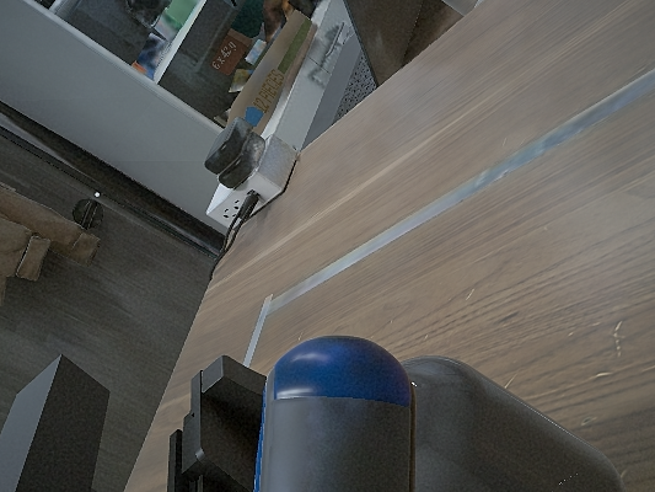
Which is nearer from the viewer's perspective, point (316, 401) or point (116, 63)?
point (316, 401)

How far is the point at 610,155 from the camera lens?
1.425 ft

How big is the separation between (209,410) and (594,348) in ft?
0.642

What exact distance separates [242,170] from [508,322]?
1.793 feet

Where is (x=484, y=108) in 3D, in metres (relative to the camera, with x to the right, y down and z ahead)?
(0.130, -0.113, 0.601)

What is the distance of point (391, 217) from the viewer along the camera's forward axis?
0.639 m

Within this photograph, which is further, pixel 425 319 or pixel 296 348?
pixel 425 319

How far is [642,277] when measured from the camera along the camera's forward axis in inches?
14.31

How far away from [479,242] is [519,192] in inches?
1.70

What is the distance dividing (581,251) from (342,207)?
36.2cm

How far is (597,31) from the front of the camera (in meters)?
0.519

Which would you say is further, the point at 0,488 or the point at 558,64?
the point at 558,64

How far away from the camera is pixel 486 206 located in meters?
0.520

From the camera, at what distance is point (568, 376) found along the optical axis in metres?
0.370

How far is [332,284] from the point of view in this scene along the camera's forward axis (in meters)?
0.667

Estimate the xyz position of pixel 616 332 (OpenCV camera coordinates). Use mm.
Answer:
(143, 43, 359)

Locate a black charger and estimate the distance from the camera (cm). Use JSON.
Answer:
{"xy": [237, 132], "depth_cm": 91.6}

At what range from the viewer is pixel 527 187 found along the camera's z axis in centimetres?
48.9
